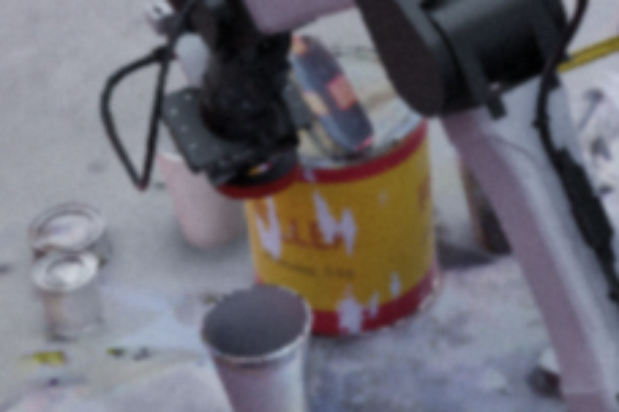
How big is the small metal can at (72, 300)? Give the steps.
Physical size ≈ 7.7 cm
Edges: (60, 251), (81, 335)
Size in the image = √((81 − 60)² + (335 − 251)²) = 87 px
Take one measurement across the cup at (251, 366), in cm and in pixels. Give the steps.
Physical size ≈ 7.8 cm
Edges: (213, 365), (310, 368)
Size in the image = √((310 − 213)² + (368 − 365)²) = 97 px
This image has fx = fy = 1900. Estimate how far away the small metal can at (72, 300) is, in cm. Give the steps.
Depth = focal length × physical size / size in the image = 1900 × 7.7 / 87 = 168.2 cm
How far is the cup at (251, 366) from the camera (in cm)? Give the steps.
Depth = focal length × physical size / size in the image = 1900 × 7.8 / 97 = 152.8 cm
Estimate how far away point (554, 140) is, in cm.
107.6
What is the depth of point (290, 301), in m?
1.552
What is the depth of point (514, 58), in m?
1.072
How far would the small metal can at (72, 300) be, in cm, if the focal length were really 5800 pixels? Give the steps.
Depth = focal length × physical size / size in the image = 5800 × 7.7 / 87 = 513.3 cm
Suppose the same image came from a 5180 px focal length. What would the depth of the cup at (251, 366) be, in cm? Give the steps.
Depth = focal length × physical size / size in the image = 5180 × 7.8 / 97 = 416.5 cm
